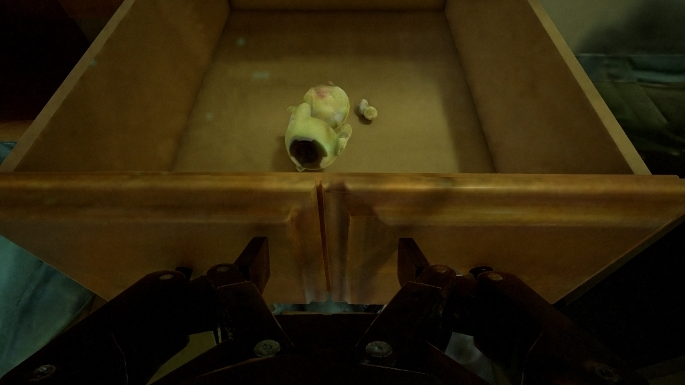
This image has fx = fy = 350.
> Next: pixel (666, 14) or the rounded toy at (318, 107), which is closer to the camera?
Closer: the rounded toy at (318, 107)
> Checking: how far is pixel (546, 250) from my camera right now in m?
The camera is 0.187 m from pixel (546, 250).
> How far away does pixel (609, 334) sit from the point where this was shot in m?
0.418 m or so.
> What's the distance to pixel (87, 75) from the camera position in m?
Depth: 0.226 m.
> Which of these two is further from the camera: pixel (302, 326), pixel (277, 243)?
Farther: pixel (277, 243)
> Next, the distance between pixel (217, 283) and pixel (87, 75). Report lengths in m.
I'd say 0.194 m.
